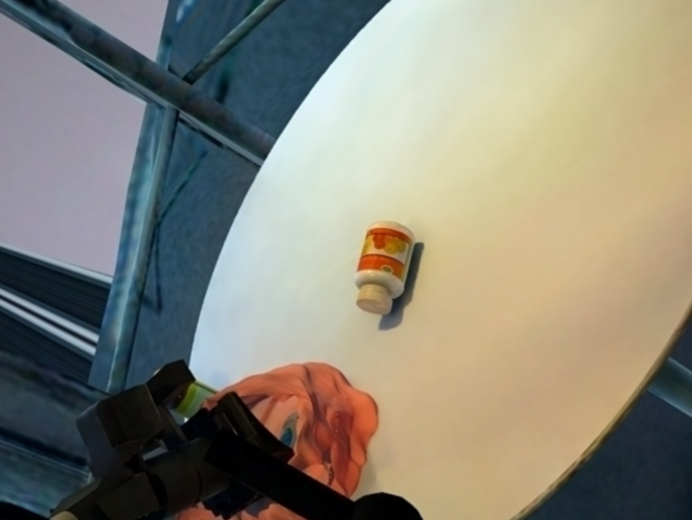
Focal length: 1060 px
Of the spot at pixel (x=415, y=502) and the spot at pixel (x=380, y=340), the lower depth value goes to the spot at pixel (x=415, y=502).
In this image, the depth of the spot at pixel (x=466, y=300) is roughly 110 cm.
The depth at the spot at pixel (x=104, y=393) is 195 cm.
Of the two, the spot at pixel (x=2, y=510) and the spot at pixel (x=336, y=199), the one nearest the camera is the spot at pixel (x=2, y=510).
The estimated depth of the spot at pixel (x=409, y=267) from the camera is 121 cm.
The straight-line distance between the spot at pixel (x=380, y=340) and the spot at pixel (x=336, y=199) is 29 cm.
